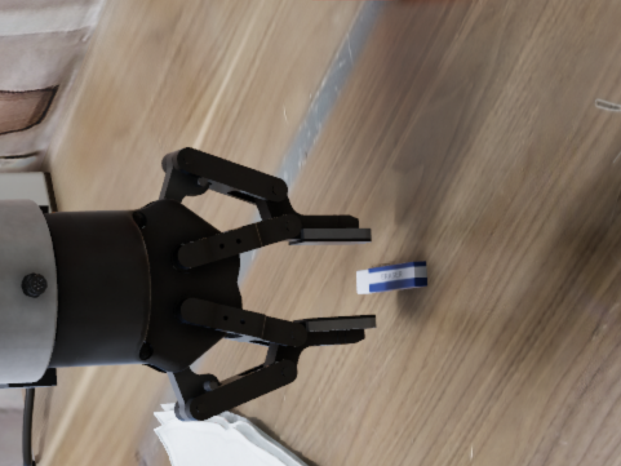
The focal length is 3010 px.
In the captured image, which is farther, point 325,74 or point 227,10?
point 227,10

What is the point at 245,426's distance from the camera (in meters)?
1.71

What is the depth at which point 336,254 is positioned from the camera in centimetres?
159.1

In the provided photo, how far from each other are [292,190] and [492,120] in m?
0.26

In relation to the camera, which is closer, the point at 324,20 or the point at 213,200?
the point at 324,20

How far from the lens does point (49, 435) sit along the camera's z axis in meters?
2.09

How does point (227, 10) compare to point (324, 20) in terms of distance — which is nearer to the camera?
point (324, 20)

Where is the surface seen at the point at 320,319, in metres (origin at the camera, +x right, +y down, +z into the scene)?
(0.005, 0.043, 1.483)

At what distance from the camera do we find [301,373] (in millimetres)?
1642

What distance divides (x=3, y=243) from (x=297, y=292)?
28.2cm

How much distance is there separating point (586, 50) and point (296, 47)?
0.35 meters

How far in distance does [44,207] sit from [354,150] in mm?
170

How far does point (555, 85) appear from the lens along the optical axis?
1343mm

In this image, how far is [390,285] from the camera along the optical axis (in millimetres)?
1505

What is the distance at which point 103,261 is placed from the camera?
1.42 m

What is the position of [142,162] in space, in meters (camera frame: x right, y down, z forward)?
(-0.105, -0.045, 1.887)

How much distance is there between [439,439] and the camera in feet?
4.83
